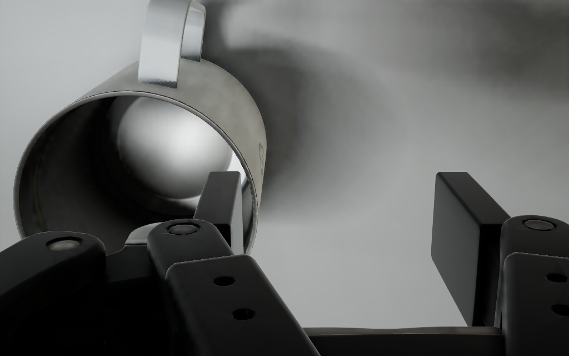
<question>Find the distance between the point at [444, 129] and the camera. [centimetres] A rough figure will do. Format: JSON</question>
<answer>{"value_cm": 32}</answer>
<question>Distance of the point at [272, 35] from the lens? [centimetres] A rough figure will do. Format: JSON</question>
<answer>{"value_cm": 31}</answer>
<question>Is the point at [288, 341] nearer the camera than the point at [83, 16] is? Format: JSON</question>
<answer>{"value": true}</answer>
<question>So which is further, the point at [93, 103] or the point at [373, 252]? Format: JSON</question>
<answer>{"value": "point at [373, 252]"}</answer>
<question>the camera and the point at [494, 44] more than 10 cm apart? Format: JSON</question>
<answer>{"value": true}</answer>
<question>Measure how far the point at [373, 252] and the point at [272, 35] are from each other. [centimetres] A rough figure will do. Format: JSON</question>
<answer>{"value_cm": 12}</answer>
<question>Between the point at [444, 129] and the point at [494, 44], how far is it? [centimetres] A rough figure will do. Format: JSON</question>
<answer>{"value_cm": 4}</answer>
